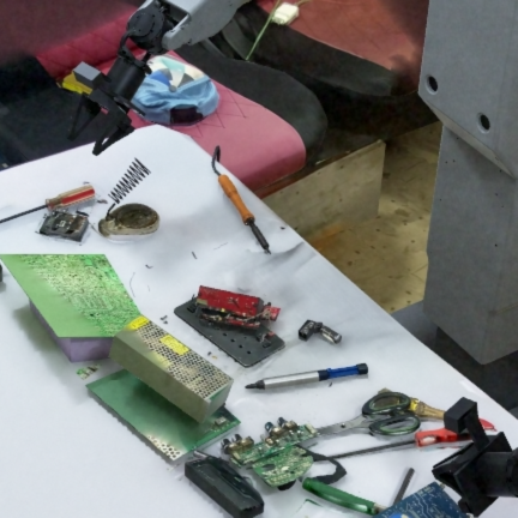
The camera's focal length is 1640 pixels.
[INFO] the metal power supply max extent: 0.18 m
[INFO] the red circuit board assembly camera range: 2.54 m
